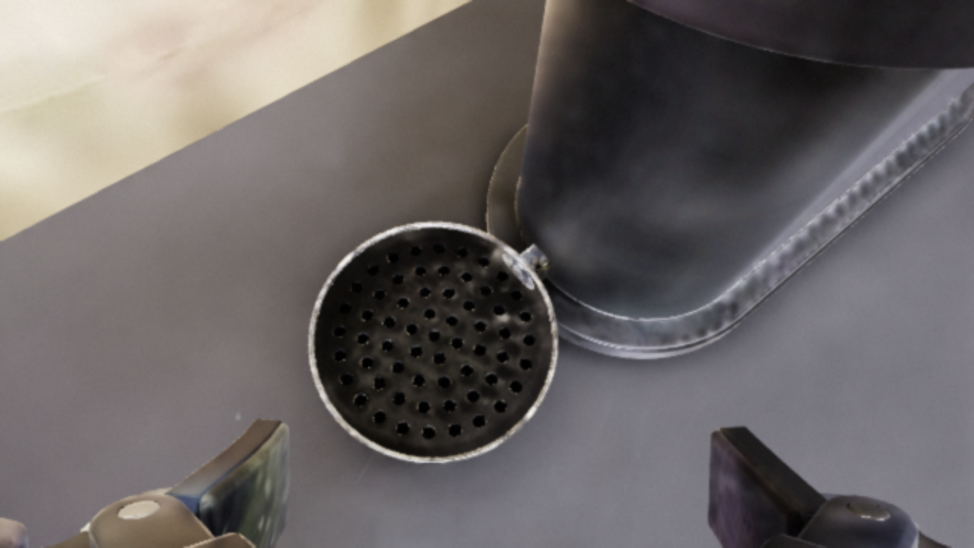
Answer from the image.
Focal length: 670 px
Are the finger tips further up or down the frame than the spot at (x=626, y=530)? Up.
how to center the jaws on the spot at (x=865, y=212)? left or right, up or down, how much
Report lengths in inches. Right 6 in, up 2 in.
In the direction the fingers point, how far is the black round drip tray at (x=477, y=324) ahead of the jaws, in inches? ~4 in.
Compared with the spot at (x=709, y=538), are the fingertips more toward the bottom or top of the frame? Top.
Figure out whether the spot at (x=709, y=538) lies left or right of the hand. Right.
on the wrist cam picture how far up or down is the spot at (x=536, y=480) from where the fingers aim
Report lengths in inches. Down 2 in.
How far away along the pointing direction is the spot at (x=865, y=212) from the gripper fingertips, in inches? ~6 in.
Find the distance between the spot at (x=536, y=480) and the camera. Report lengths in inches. ~10 in.
